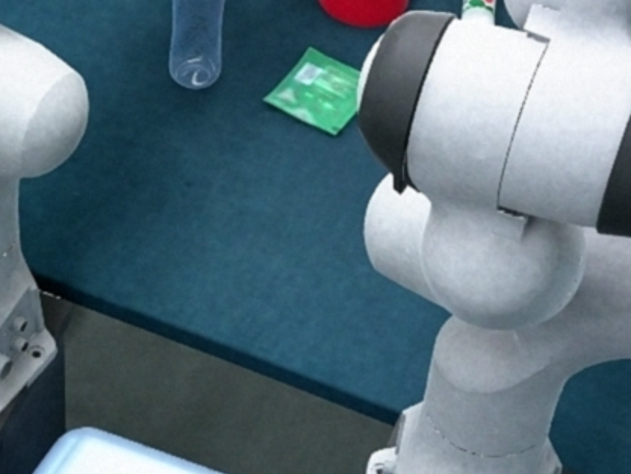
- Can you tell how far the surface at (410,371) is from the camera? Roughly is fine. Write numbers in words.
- Two hundred three centimetres
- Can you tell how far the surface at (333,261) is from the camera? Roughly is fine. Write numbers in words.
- Two hundred twelve centimetres
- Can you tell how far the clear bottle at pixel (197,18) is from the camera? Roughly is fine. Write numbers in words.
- Two hundred eighteen centimetres
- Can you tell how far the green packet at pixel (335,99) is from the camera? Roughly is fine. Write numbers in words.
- Two hundred twenty-five centimetres
